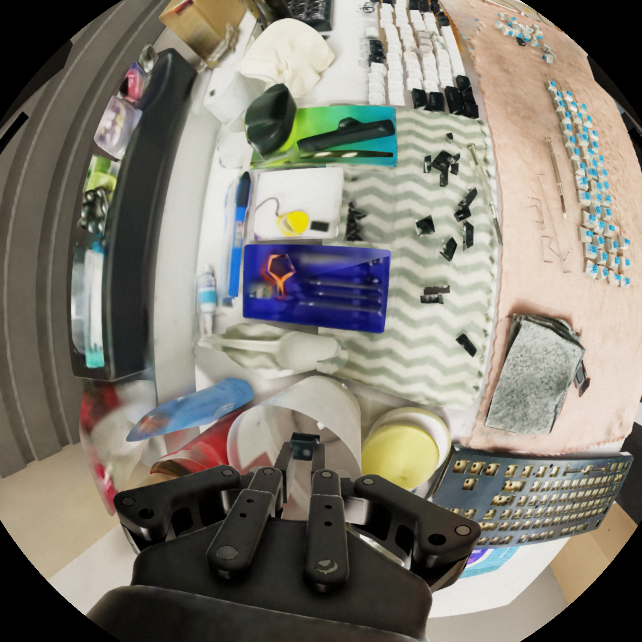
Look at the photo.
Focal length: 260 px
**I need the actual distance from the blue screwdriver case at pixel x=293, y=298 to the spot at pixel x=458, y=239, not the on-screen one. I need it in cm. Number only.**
14.8

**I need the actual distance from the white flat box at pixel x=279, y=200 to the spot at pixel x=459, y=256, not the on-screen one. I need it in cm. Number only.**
16.1

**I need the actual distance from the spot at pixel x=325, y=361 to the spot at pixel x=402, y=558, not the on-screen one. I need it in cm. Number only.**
16.4

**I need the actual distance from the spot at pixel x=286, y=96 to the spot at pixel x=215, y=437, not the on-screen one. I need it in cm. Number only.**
29.4

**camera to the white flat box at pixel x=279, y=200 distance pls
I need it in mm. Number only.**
211

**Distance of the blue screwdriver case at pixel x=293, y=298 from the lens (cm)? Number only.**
21.8

